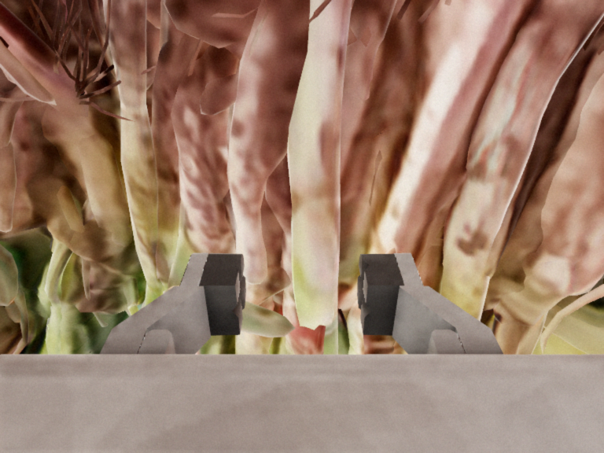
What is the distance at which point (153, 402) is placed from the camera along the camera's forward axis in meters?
0.074

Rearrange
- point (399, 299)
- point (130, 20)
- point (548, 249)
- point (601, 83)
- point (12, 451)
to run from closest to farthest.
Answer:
1. point (12, 451)
2. point (399, 299)
3. point (130, 20)
4. point (601, 83)
5. point (548, 249)

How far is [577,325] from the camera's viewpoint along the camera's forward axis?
24.0cm

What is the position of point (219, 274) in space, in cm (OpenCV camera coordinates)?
(-2.2, 1.3, 12.0)

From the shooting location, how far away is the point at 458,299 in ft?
0.718

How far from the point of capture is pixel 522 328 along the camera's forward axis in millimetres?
249

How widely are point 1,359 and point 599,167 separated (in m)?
0.204

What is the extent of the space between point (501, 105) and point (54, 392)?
0.158 metres

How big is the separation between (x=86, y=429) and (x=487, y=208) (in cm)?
16.2

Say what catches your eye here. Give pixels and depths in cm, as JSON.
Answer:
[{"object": "green onion", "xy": [312, 246], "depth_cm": 18.7}]

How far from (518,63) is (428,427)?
0.417ft

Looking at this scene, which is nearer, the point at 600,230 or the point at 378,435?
the point at 378,435

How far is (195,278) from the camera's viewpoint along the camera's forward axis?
11.8cm

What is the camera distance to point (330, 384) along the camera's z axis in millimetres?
77

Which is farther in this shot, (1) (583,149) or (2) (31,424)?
(1) (583,149)

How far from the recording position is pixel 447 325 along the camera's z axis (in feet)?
0.337

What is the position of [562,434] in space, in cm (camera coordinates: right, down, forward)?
(4.1, 3.2, 7.0)

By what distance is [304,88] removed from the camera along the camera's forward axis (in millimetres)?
140
